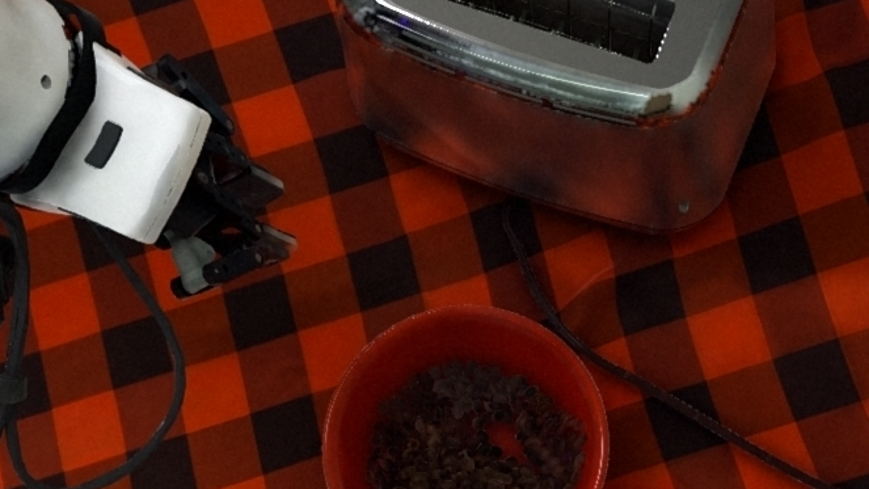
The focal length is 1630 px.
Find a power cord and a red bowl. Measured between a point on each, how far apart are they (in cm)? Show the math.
Power cord: at (674, 401), depth ≈ 94.8 cm
Red bowl: at (568, 391), depth ≈ 92.8 cm
Gap across the image ≈ 6.5 cm
Depth gap = 94.8 - 92.8 = 2.0 cm
Total distance = √(gap across the image² + depth gap²) = √(6.5² + 2.0²) = 6.8 cm
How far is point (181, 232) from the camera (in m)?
0.788
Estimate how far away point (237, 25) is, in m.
1.058
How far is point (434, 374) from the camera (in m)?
0.957
